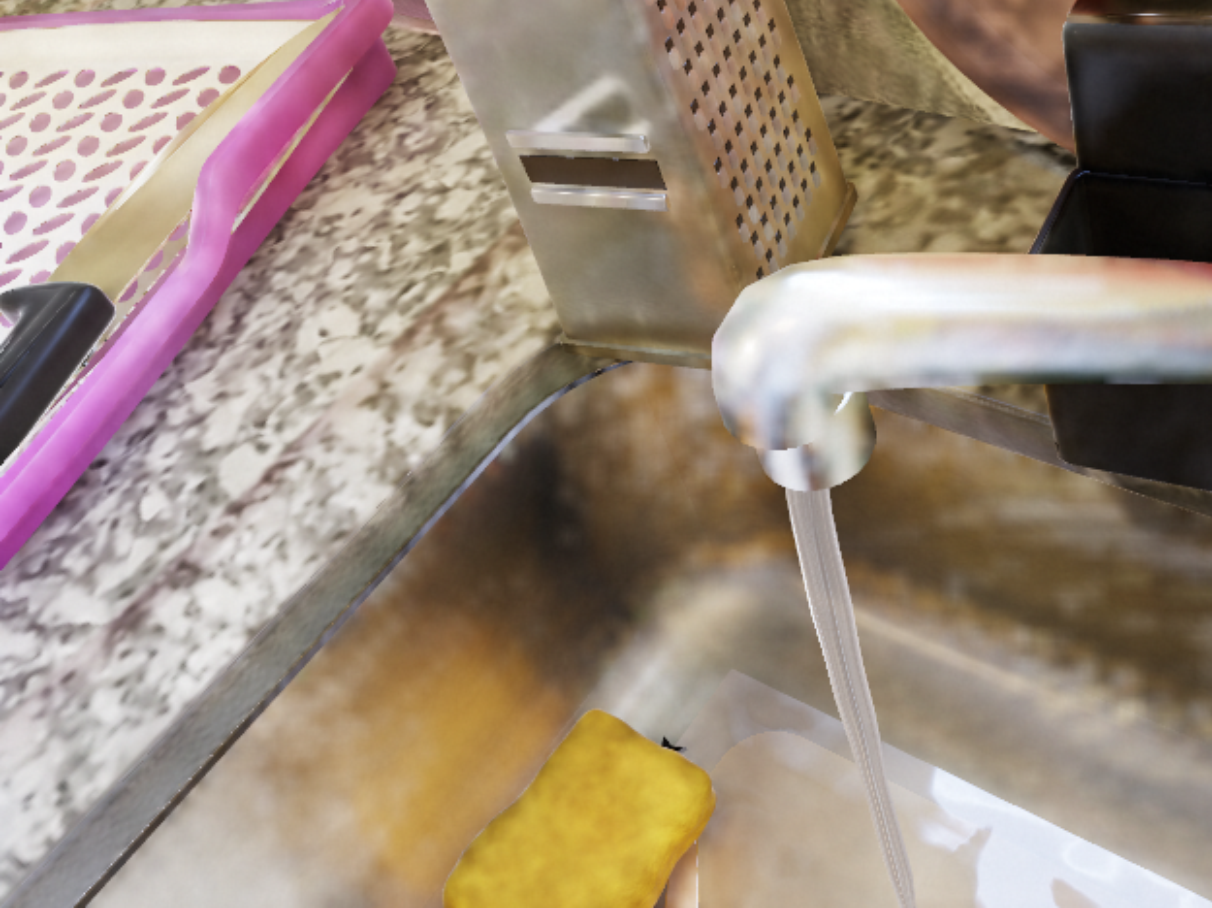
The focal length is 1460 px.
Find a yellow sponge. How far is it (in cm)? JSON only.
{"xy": [542, 852], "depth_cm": 48.4}
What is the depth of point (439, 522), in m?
0.48
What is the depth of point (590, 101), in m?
0.39
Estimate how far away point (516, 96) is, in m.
0.40
